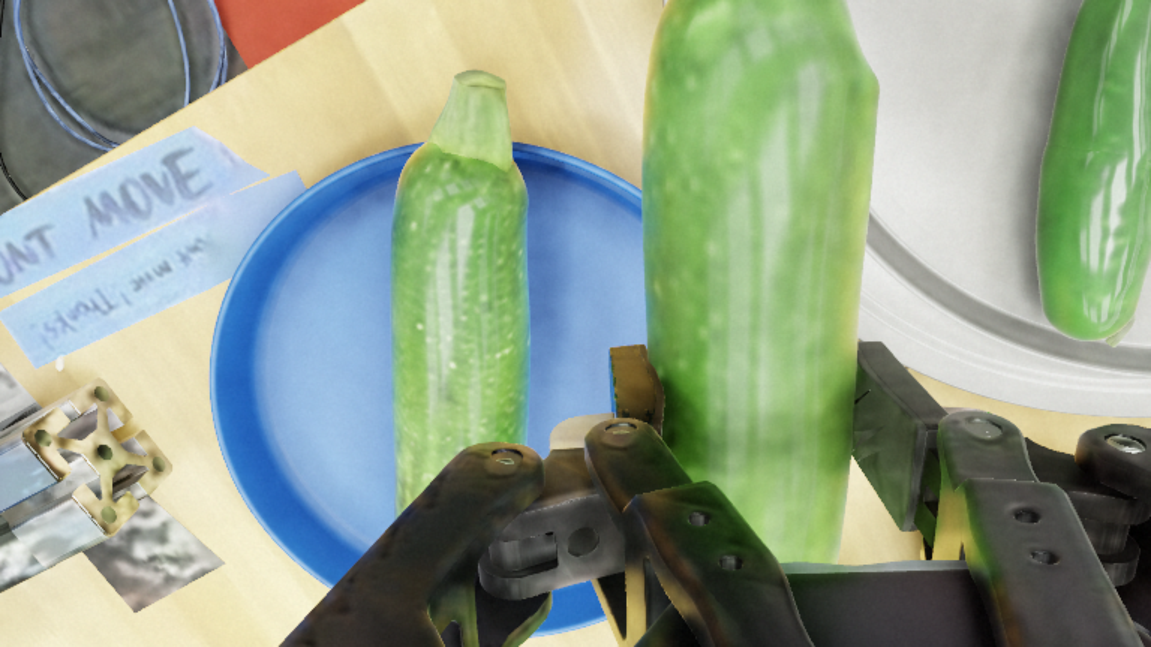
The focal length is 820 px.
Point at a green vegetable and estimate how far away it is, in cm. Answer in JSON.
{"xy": [456, 280], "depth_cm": 22.6}
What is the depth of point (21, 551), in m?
0.276
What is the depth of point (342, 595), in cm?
9.5
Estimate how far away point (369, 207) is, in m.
0.272
